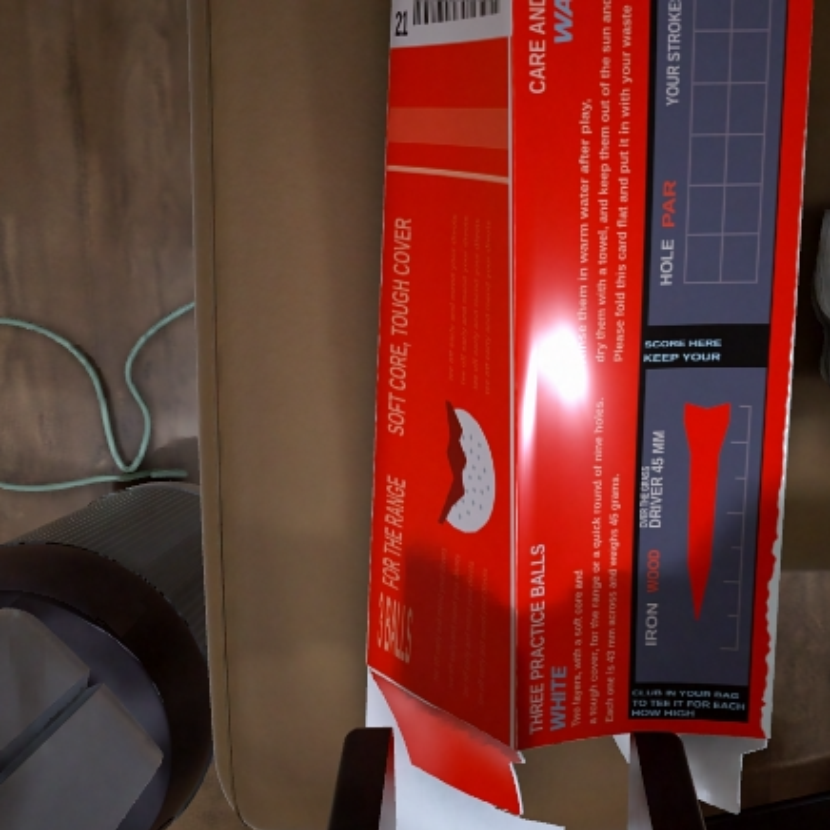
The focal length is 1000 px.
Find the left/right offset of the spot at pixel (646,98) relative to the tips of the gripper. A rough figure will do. 2 centimeters right
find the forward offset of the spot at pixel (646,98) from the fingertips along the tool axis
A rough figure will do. 4 centimeters
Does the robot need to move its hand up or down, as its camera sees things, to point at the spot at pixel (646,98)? Up
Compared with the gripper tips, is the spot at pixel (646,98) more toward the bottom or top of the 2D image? Top
